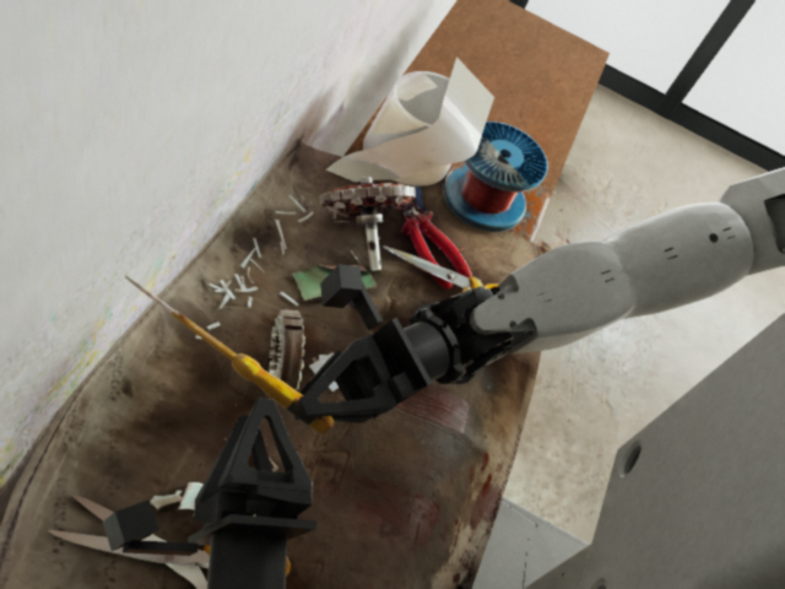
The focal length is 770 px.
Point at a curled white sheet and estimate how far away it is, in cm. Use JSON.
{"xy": [450, 127], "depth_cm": 103.2}
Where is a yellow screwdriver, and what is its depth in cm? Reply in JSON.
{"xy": [252, 373], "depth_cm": 64.0}
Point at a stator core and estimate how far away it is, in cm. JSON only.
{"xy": [288, 368], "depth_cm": 81.0}
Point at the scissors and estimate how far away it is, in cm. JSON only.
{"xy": [459, 281], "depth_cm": 101.9}
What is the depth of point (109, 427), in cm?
80.2
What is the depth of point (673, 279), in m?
0.80
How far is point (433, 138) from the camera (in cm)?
102.7
